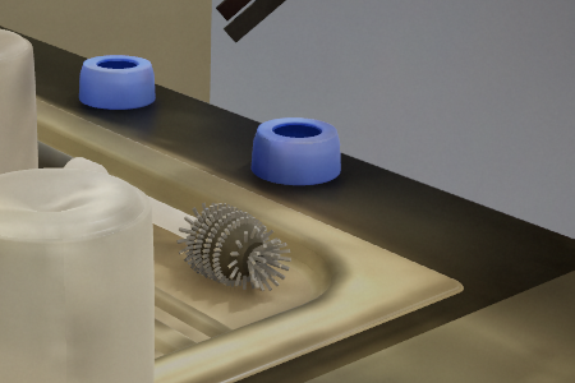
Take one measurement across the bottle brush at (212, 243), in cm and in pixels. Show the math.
Physical span: about 3.1 cm
Opposite edges: (200, 273), (229, 205)
Apparent span = sqrt((229 - 200)^2 + (273 - 205)^2) = 74 px
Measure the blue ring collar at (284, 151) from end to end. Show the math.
Physical span: about 4.2 cm
Opposite edges: (253, 151), (339, 151)
Apparent span = 339 - 253 = 86 px
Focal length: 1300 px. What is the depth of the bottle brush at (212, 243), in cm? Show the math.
Depth = focal length * physical span / apparent span = 1300 * 3.1 / 74 = 54.5 cm
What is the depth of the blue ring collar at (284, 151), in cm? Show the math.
Depth = focal length * physical span / apparent span = 1300 * 4.2 / 86 = 63.5 cm
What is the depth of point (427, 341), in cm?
47.9
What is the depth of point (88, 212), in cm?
32.2
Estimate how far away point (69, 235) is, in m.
0.314
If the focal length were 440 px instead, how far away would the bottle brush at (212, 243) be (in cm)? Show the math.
Depth = focal length * physical span / apparent span = 440 * 3.1 / 74 = 18.4 cm
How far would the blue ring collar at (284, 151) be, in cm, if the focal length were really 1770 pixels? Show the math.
Depth = focal length * physical span / apparent span = 1770 * 4.2 / 86 = 86.4 cm
